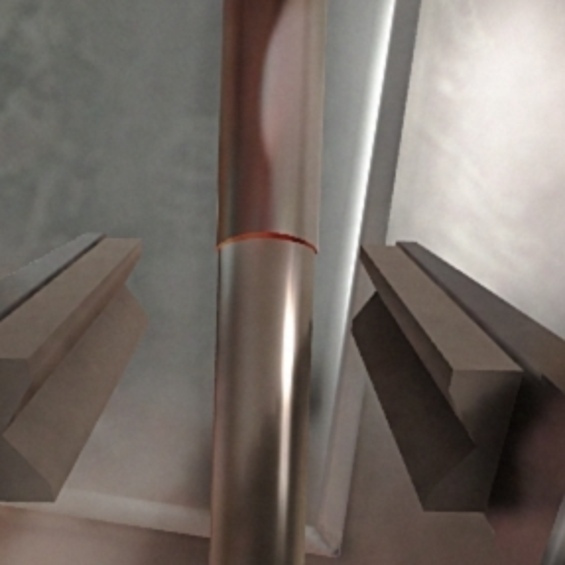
the camera and pixel (485, 294) more than 20 centimeters apart? Yes or no?
Answer:
No.
Tell me how much more distant pixel (164, 365) is than pixel (241, 347). (in centimeters)
Answer:
3.2
between pixel (152, 89) and pixel (162, 416) which is further from camera
Answer:
pixel (152, 89)
Could you estimate how far pixel (410, 310) is from the camera? (in centimeters)
Answer:
7.6
